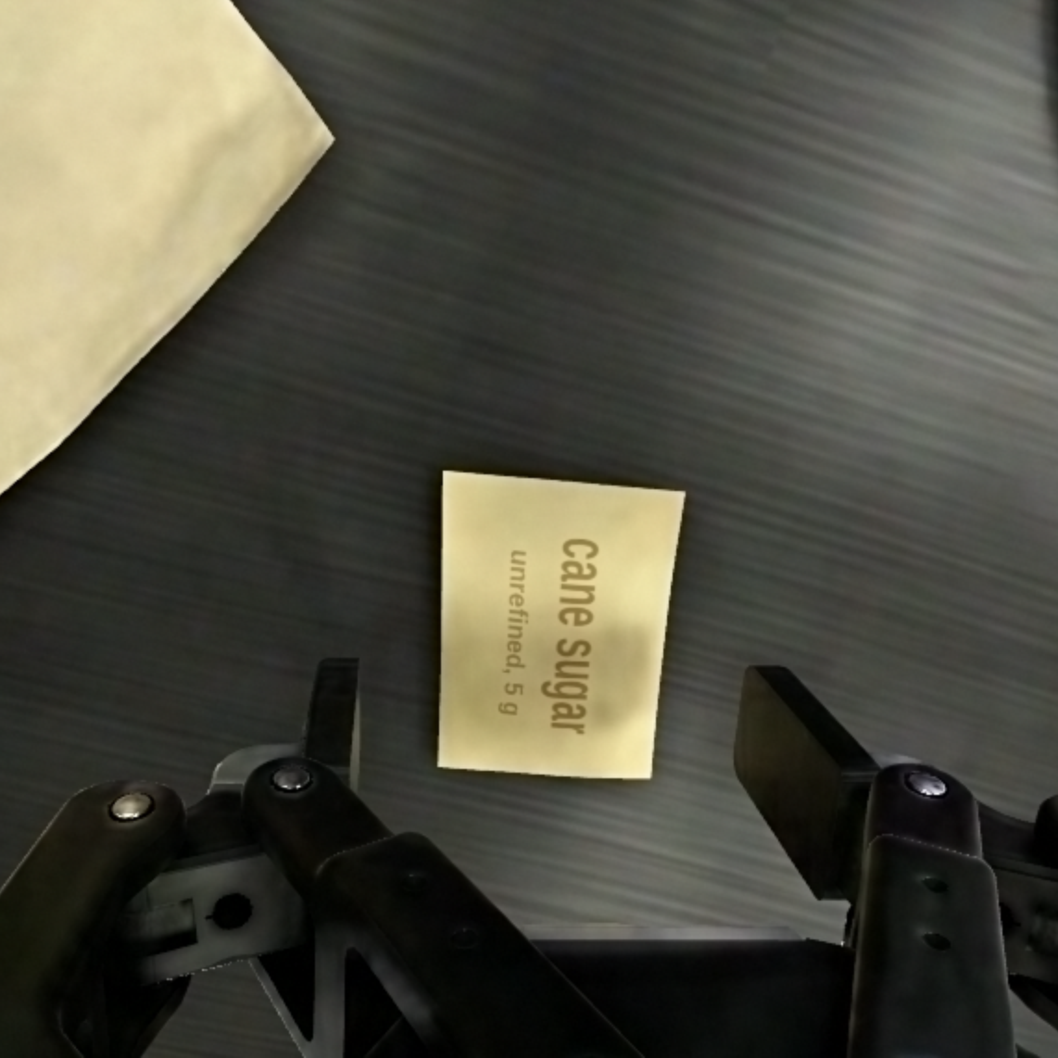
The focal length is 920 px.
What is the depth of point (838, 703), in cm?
19.5
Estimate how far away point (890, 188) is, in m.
0.165
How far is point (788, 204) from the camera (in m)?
0.165
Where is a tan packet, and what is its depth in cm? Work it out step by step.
Position in the image: (536, 627)
Endpoints: (441, 618), (664, 637)
Size in pixels = √((664 - 441)² + (637 - 618)²) = 224 px
Physical size ≈ 4.5 cm
Distance = focal length · physical size / size in pixels = 920 · 4.5 / 224 = 18.5 cm
